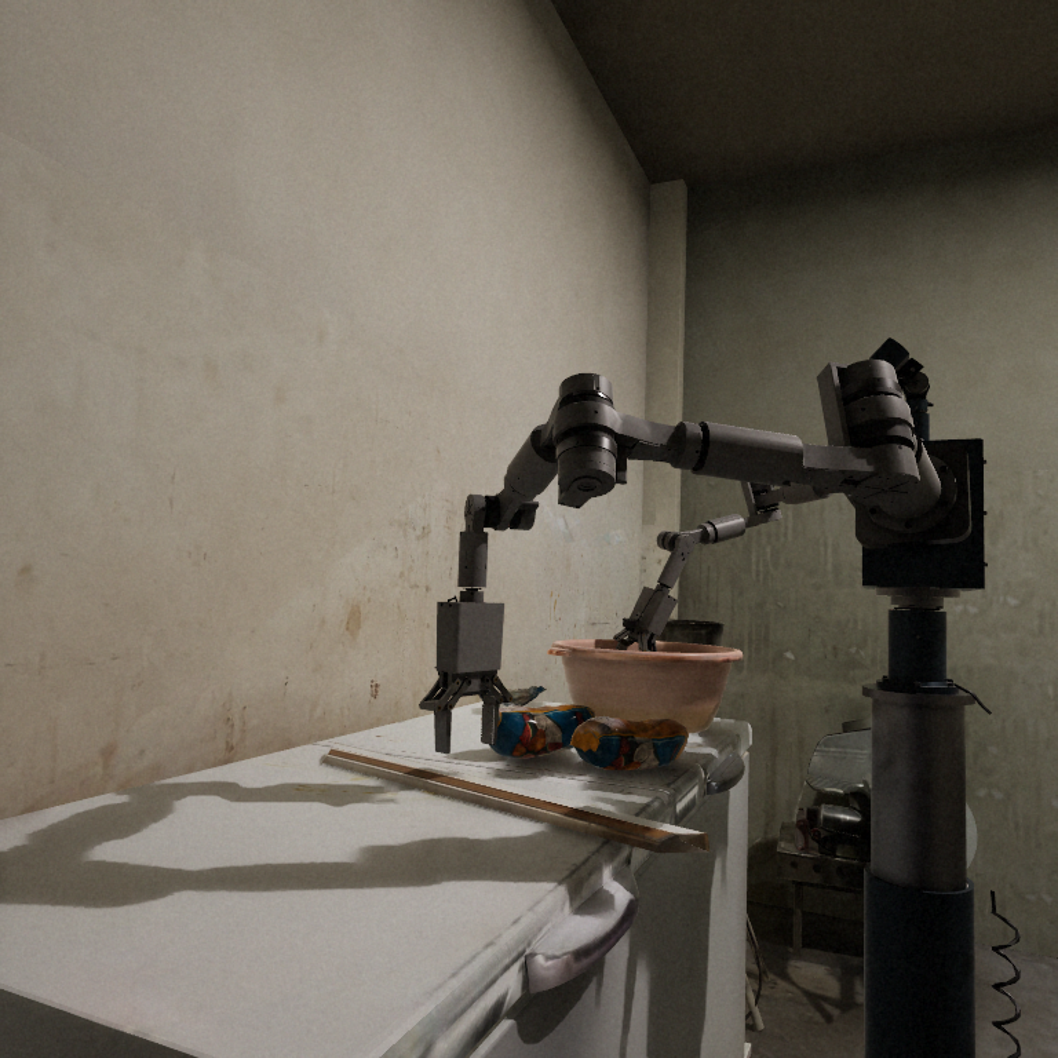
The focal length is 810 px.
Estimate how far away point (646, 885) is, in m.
1.034
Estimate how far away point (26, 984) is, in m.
0.550
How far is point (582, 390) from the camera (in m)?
0.872
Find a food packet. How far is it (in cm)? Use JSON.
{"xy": [597, 745], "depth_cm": 126.4}
